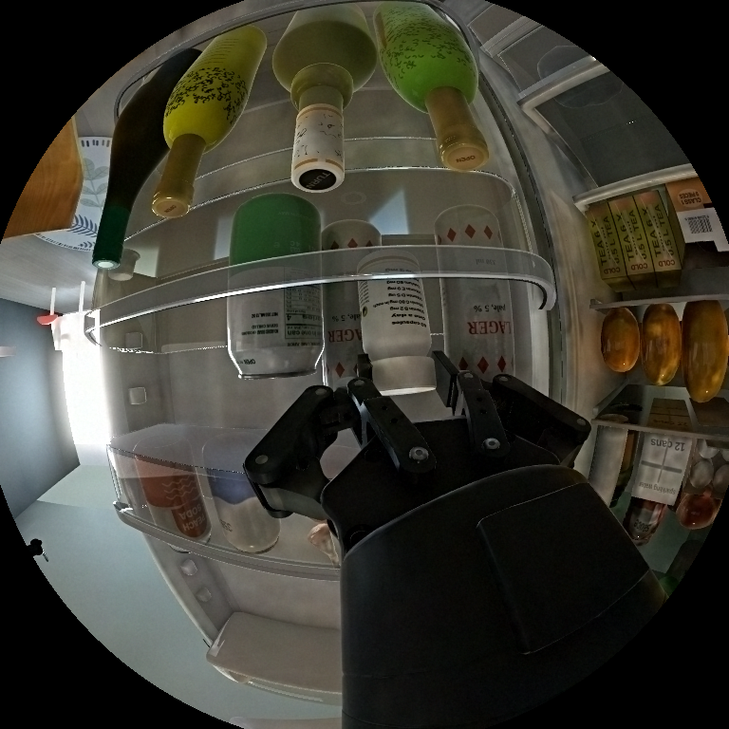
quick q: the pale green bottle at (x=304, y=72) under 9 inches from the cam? Yes.
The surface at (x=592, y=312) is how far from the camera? About 11.8 inches.
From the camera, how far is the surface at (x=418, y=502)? About 2.6 inches.
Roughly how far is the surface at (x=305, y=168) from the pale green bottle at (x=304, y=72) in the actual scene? About 3.6 inches.
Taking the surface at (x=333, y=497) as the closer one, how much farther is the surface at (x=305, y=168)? About 1.4 inches.
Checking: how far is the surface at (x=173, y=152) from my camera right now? About 4.1 inches.
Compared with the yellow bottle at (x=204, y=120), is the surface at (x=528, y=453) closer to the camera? Yes.
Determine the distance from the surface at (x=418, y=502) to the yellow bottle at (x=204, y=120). About 9.8 inches.
